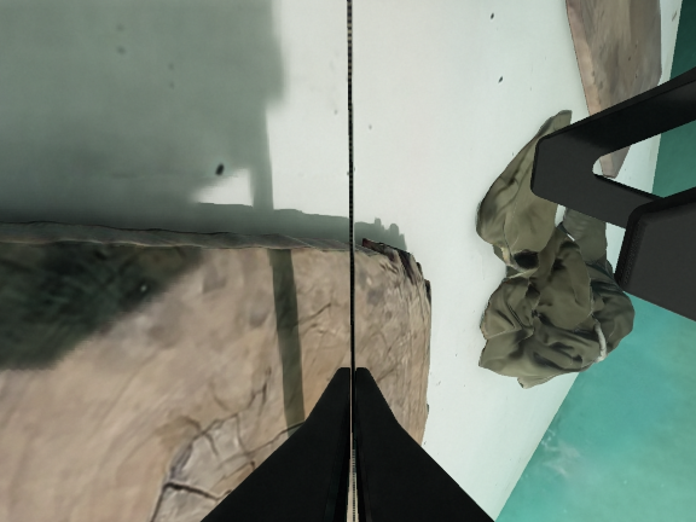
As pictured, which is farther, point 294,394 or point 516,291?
point 516,291

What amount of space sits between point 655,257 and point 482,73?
0.863 ft

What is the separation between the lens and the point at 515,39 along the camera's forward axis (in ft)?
1.058

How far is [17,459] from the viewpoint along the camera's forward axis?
13.8 centimetres

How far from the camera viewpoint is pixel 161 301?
15.7cm

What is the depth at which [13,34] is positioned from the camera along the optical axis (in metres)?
0.133

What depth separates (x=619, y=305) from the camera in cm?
44.7

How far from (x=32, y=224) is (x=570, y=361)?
405 mm

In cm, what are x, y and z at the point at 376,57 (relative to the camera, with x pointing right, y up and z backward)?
(1.4, 10.0, -23.4)

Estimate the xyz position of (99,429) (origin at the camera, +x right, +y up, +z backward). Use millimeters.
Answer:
(-79, -54, -154)

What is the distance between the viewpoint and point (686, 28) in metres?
1.429

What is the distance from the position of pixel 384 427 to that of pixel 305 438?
1.5 centimetres

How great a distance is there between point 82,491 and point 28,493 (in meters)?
0.017

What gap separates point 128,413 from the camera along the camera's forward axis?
0.160 metres

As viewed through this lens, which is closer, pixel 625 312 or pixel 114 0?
pixel 114 0

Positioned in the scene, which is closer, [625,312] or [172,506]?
[172,506]

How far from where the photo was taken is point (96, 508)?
0.162m
